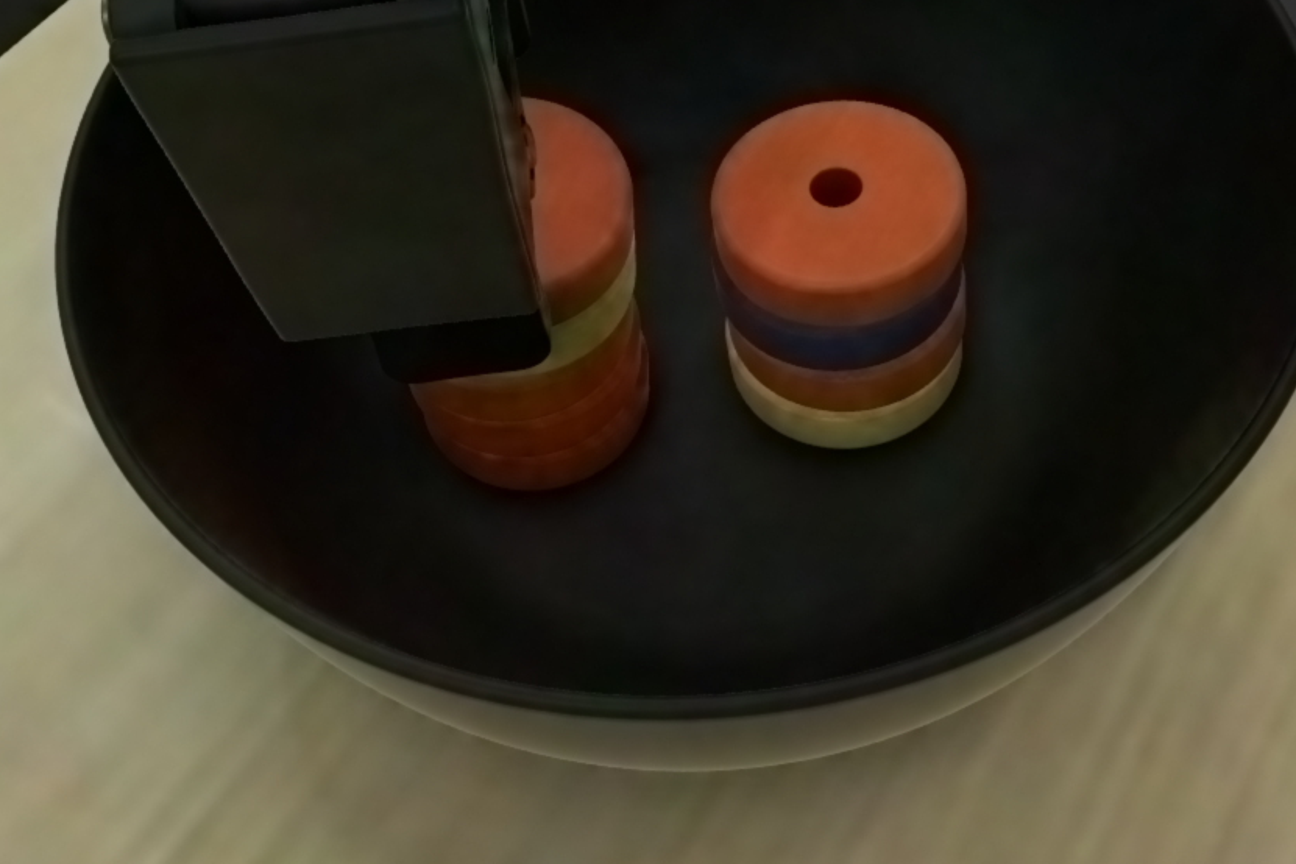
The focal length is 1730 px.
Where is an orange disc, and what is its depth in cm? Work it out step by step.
Position in the image: (889, 239)
Endpoints: (711, 214), (966, 214)
Apparent size = 966 - 711 = 255 px
True size ~ 3.6 cm
Depth = focal length * true size / apparent size = 1730 * 3.6 / 255 = 24.4 cm
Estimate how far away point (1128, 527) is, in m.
0.232
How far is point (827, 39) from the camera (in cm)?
31.0
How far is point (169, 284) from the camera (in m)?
0.258
